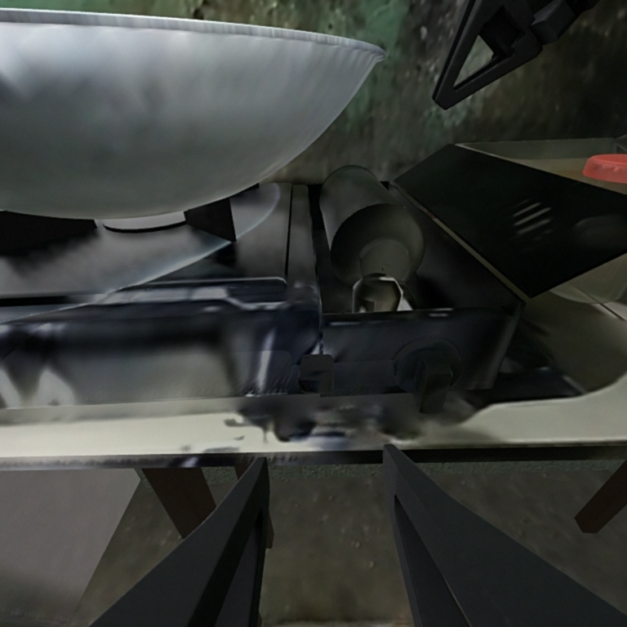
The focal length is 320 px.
Prompt: Quick one: depth of the spot at pixel <514, 305>, in meters? A rough figure will do. Number only.
Response: 0.14

Prompt: depth check: the silver wok @ <144, 154> vs the grey gas canister @ <384, 243>, which is farther
Response: grey gas canister

Prompt: The spot at pixel <505, 197> or the spot at pixel <156, 348>: which one is nearer the camera?
Response: spot at pixel <156, 348>

Prompt: How far is the grey gas canister @ <384, 243> located from the silver wok @ <144, 154>, in meters? A rough figure will do. Number only.
Response: 0.13

Prompt: Is the spot at pixel <495, 266> less than 0.3 meters away from where the picture was taken? Write 1 for yes and 0 for no.
Response: 1

Prompt: How much distance separates the camera from the spot at pixel <218, 265>, in meters? A rough figure will do. Number only.
Response: 0.17

Prompt: Can you tell how far the spot at pixel <521, 288> is from the camera, in meters? A rough figure will do. Number only.
Response: 0.15

Prompt: Taking 0.29 meters as the threshold, is the spot at pixel <137, 375> beyond it from the camera? Write 1 for yes and 0 for no.
Response: 0

